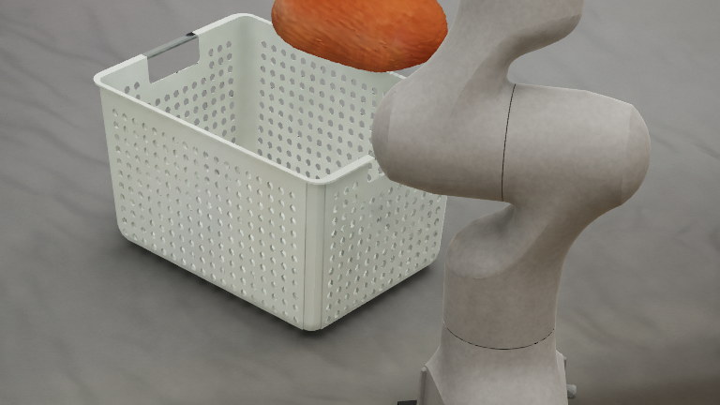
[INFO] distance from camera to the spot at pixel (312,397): 2.17 m
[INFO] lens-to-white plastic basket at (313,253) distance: 2.19 m
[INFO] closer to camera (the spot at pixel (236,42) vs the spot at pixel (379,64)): the spot at pixel (379,64)
